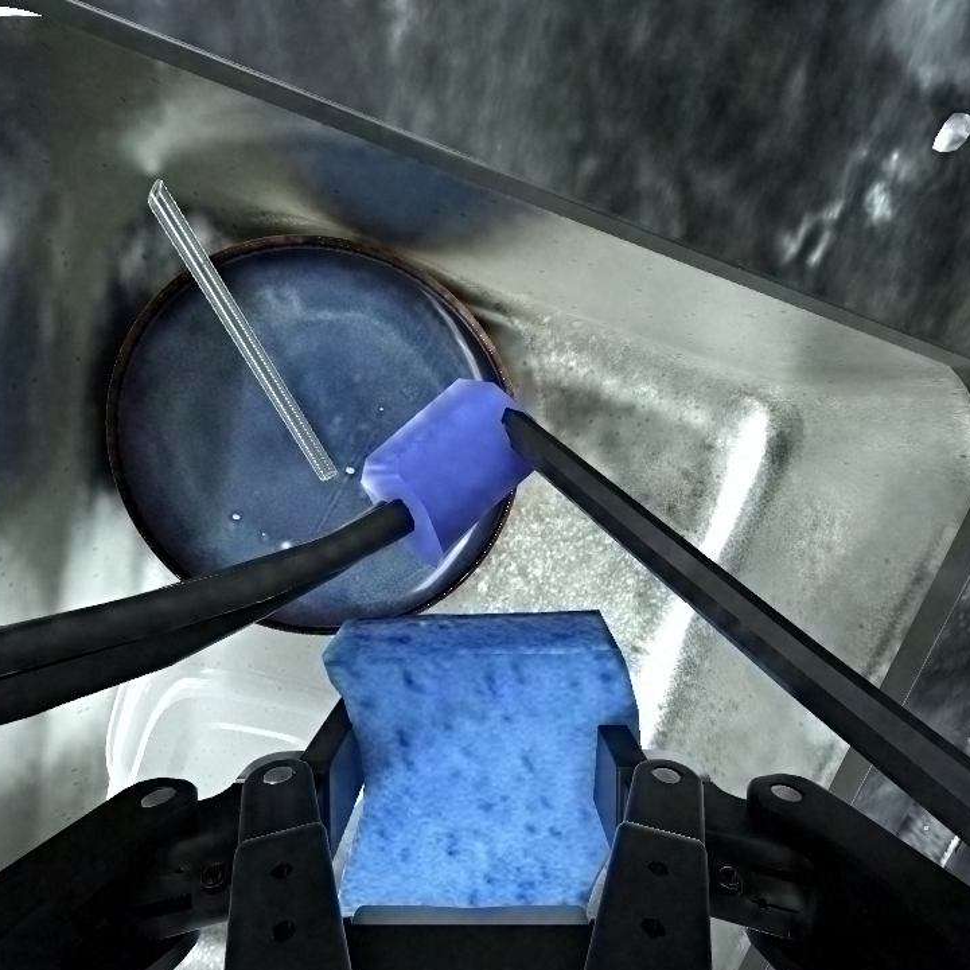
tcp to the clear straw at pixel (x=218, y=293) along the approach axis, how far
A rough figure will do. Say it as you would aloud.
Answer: ten centimetres
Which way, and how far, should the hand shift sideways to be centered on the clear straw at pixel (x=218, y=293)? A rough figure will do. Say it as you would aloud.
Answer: twelve centimetres left
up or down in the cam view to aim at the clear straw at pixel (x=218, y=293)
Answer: up
